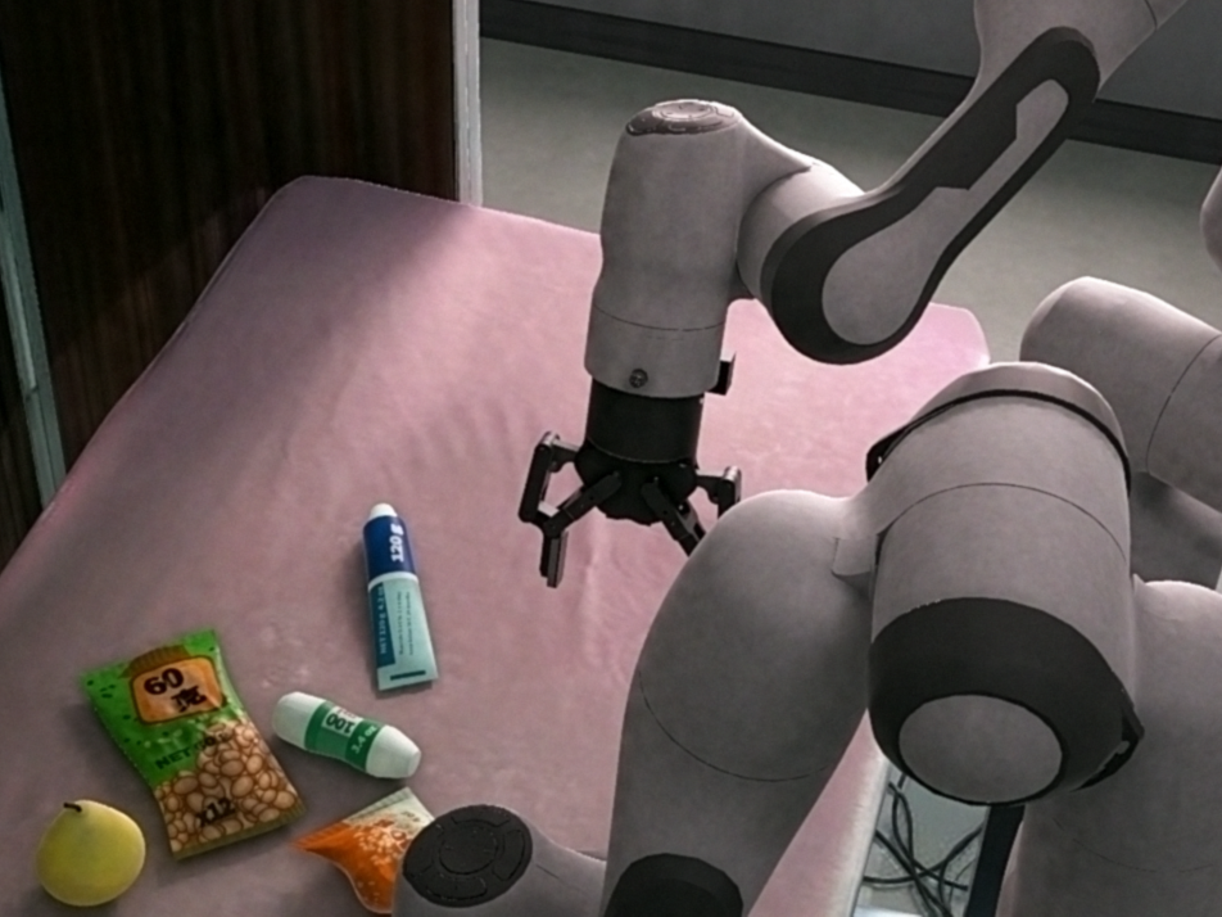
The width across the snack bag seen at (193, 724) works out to 0.3 ft.
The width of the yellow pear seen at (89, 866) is 0.2 ft.
